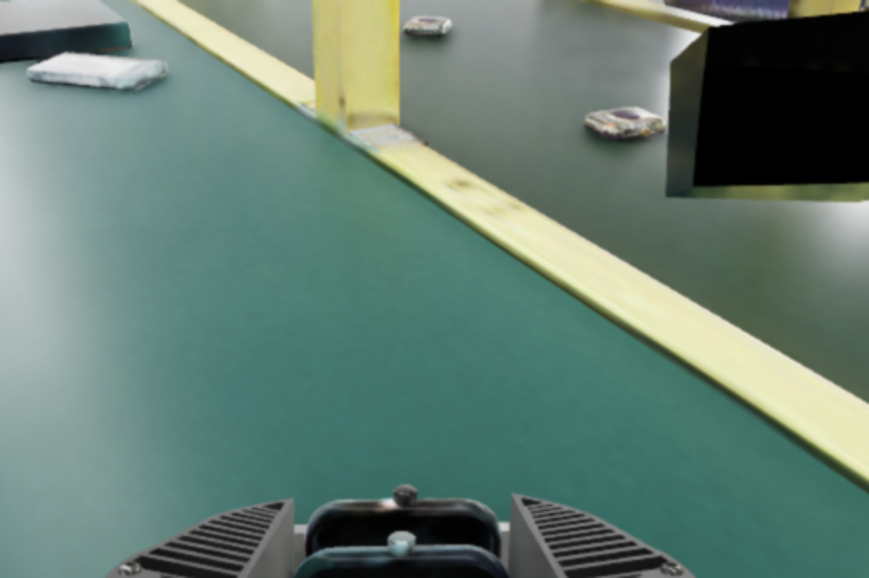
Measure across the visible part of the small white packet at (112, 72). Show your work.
Actual size ≈ 9.0 cm
Opposite edges: (33, 66), (160, 76)
Size in the image = √((160 − 33)² + (76 − 66)²) = 127 px
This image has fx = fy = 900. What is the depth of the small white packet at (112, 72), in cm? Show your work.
Distance from the camera = focal length × actual size ÷ size in the image = 900 × 9.0 ÷ 127 = 63.8 cm
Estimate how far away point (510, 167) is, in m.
0.524
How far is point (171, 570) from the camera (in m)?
0.156
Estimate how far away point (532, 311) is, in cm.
37.1
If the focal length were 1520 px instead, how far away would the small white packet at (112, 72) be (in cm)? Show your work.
Distance from the camera = focal length × actual size ÷ size in the image = 1520 × 9.0 ÷ 127 = 107.7 cm
